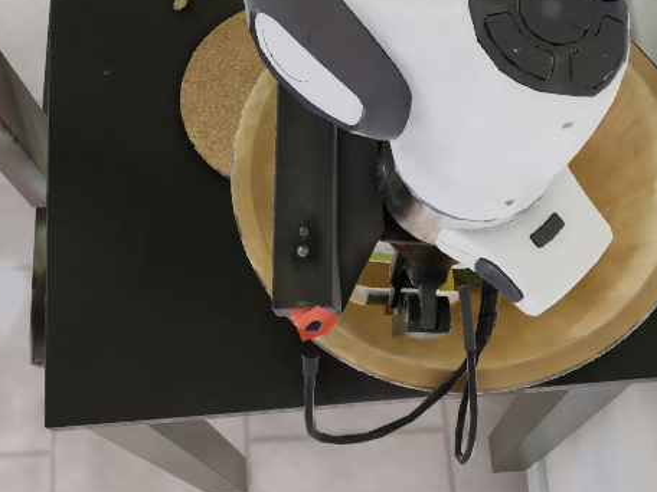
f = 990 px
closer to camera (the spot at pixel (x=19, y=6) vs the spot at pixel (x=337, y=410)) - the spot at pixel (x=337, y=410)
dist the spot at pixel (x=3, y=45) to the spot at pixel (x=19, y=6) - 0.3 feet
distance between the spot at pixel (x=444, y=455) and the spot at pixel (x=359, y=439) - 3.1 feet
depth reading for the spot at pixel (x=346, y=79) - 1.4 feet
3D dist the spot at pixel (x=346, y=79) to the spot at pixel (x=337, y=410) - 3.7 feet
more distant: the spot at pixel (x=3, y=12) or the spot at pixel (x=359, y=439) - the spot at pixel (x=3, y=12)
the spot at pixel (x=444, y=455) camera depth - 4.9 feet
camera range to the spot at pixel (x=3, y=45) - 5.8 feet
